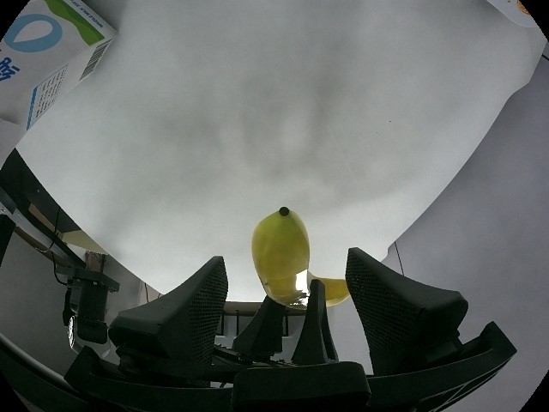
| distance between the spot at pixel (316, 102) and the yellow banana at pixel (274, 242) | 11 centimetres |
| closer to camera (the spot at pixel (316, 102) vs the spot at pixel (419, 234)) | the spot at pixel (316, 102) |
| more distant of the spot at pixel (220, 133) / the spot at pixel (292, 226) | the spot at pixel (220, 133) |
| z offset the spot at pixel (281, 148) from the spot at pixel (126, 6) | 11 centimetres |
| the yellow banana at pixel (274, 242) depth value | 9 centimetres |
| the spot at pixel (516, 263) range from camera | 12 centimetres |
